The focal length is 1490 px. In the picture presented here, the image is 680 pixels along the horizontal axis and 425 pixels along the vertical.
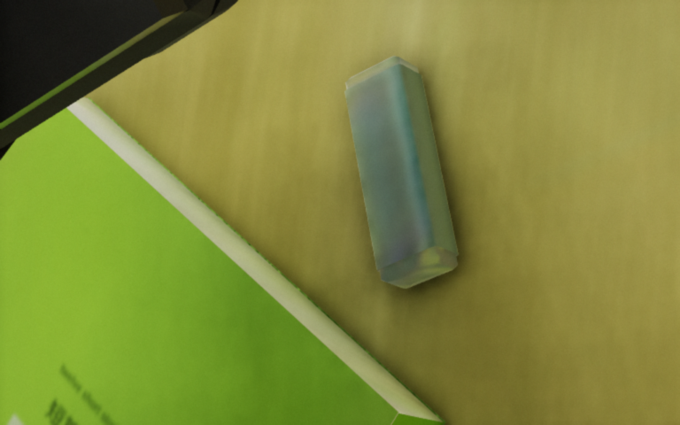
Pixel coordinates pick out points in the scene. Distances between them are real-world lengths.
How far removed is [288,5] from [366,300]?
8.2 centimetres

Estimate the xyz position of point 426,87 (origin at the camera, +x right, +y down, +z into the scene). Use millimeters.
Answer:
(20, -28, 338)

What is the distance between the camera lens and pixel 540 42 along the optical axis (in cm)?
32.2

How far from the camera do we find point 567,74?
1.037 feet

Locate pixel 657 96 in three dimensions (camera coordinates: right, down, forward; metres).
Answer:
(0.064, -0.023, 0.302)

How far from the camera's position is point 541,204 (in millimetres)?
312

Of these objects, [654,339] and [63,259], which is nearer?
[654,339]

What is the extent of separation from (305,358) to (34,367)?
8.6 cm

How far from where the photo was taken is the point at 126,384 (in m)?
0.348

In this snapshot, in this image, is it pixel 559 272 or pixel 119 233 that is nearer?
pixel 559 272

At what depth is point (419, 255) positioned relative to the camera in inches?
12.46

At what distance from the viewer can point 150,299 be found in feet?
1.146

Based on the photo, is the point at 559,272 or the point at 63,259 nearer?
the point at 559,272

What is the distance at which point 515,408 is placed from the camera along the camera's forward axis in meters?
0.304

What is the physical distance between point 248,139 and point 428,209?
0.220 ft

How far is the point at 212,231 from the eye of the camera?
35.1 centimetres
